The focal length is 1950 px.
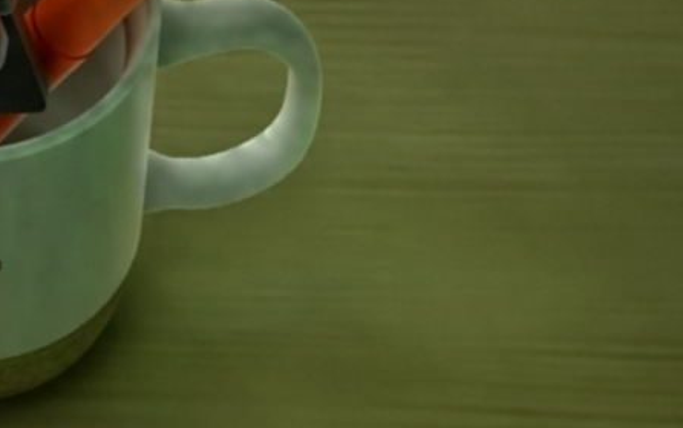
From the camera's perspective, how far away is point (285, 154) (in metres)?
0.479

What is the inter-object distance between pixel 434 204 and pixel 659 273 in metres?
0.063

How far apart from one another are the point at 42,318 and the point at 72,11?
7.7 cm

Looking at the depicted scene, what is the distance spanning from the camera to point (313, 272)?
1.727 ft

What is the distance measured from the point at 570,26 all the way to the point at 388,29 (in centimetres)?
5.5

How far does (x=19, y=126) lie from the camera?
1.679 ft

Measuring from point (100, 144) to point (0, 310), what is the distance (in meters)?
0.055

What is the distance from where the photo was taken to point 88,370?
0.500 m

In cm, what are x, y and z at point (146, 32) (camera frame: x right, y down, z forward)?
(-4.2, -3.9, 41.9)

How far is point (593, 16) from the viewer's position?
59.1cm

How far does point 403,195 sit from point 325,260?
0.104ft

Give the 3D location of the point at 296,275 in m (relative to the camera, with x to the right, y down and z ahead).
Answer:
(-0.012, 0.016, 0.525)

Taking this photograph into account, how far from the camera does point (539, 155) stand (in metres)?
0.559

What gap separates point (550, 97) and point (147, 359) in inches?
5.81

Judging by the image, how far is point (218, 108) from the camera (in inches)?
21.81

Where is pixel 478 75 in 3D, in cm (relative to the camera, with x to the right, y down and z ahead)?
(4.0, -4.0, 57.3)

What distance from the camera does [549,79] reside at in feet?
1.887

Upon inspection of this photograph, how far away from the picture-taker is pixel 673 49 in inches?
23.13
